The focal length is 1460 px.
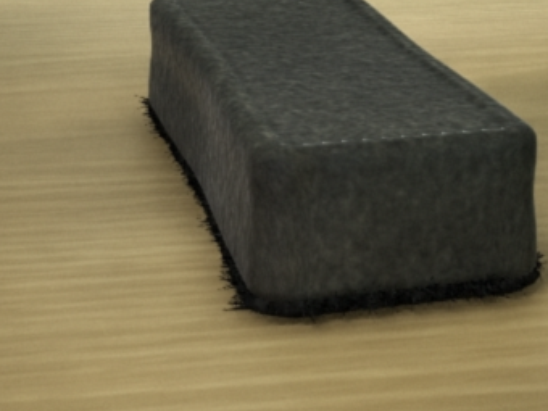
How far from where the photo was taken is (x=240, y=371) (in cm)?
22.5

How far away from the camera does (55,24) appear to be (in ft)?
1.434

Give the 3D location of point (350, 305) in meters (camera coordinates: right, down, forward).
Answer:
(0.013, 0.017, 0.242)

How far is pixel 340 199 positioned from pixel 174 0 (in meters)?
0.117

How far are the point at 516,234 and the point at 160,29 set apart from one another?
0.373 ft

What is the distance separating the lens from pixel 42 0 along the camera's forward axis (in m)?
0.468

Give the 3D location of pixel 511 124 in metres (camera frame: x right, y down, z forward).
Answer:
(0.040, -0.014, 0.245)

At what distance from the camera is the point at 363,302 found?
241 mm

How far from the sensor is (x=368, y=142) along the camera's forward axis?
9.32 inches

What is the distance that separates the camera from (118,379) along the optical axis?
22.4cm

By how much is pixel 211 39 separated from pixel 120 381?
0.102 metres

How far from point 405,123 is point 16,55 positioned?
183 millimetres

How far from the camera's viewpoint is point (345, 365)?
0.227m

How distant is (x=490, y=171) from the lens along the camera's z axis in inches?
9.46

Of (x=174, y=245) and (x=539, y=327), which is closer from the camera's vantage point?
(x=539, y=327)

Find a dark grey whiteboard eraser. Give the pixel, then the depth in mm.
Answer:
[410, 184], 238 mm
